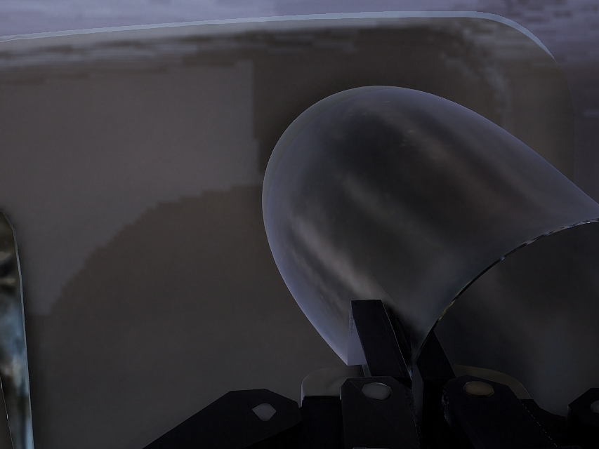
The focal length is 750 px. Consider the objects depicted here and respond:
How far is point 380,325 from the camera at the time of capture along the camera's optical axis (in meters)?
0.151

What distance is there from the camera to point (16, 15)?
187 millimetres

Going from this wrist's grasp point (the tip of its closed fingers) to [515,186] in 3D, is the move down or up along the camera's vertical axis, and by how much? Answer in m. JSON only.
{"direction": "up", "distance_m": 0.035}

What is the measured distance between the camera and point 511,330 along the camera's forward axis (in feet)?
0.795

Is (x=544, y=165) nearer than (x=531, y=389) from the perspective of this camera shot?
Yes

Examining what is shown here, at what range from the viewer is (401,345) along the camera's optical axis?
150 millimetres

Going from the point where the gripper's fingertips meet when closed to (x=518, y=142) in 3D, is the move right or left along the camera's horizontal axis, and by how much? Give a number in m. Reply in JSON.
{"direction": "right", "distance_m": 0.041}

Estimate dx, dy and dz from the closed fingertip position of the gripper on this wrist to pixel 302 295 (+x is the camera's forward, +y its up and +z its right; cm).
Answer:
(4.7, 0.6, -1.7)

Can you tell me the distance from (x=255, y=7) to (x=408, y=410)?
0.135m

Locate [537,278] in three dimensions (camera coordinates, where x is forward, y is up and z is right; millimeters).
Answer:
(245, -17, 77)

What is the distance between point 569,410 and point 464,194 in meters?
0.060

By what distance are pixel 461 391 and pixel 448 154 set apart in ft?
0.255

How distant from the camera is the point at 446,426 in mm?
123

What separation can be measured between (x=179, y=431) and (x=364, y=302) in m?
0.063

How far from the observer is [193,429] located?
0.110m

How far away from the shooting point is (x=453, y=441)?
12.2 cm

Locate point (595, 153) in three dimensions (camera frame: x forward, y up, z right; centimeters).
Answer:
(25.9, 2.4, 10.1)

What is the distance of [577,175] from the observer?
270 mm

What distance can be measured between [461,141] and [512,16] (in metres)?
0.077

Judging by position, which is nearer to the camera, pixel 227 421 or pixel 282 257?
pixel 227 421

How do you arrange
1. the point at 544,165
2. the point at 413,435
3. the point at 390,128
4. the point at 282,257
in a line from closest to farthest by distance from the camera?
the point at 413,435
the point at 544,165
the point at 390,128
the point at 282,257

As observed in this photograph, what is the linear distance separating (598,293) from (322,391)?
0.110 m

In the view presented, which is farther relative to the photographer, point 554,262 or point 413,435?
point 554,262

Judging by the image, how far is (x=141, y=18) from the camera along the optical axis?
215 mm

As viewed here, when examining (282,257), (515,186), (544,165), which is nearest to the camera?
(515,186)

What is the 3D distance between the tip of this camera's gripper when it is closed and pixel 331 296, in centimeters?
2.5

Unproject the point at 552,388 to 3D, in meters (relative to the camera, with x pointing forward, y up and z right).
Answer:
(0.207, -0.045, 0.069)
